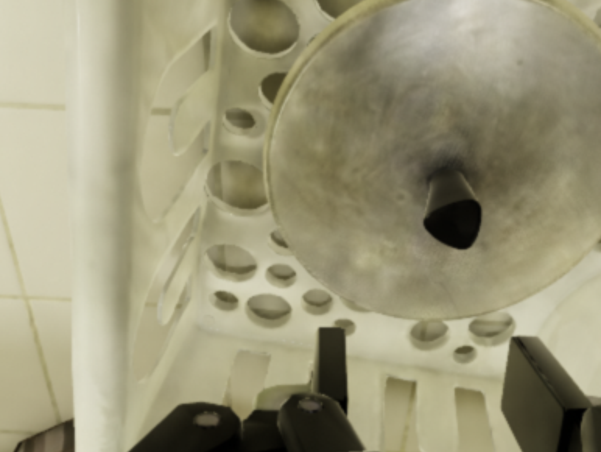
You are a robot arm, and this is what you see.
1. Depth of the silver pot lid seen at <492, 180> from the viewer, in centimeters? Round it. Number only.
28
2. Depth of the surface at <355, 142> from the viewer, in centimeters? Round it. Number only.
28
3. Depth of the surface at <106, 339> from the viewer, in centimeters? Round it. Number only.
23
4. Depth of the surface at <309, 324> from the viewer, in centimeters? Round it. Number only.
35
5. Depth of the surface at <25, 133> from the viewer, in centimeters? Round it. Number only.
32
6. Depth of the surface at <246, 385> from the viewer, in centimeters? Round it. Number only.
40
